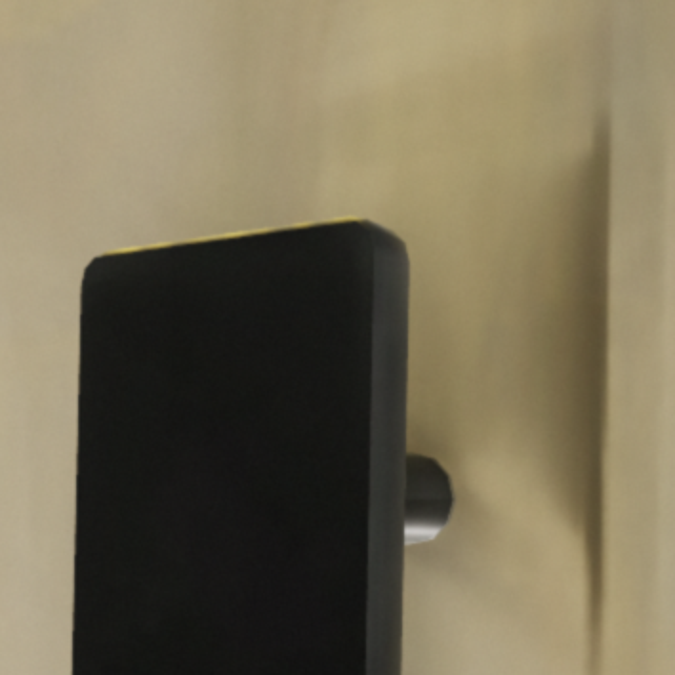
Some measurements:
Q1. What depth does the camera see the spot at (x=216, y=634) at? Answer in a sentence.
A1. The camera is 8.3 cm from the spot at (x=216, y=634).

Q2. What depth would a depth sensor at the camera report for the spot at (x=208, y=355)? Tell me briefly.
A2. 8.6 cm from the camera.

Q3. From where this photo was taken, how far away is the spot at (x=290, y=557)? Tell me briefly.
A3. Estimated at 8.0 cm.

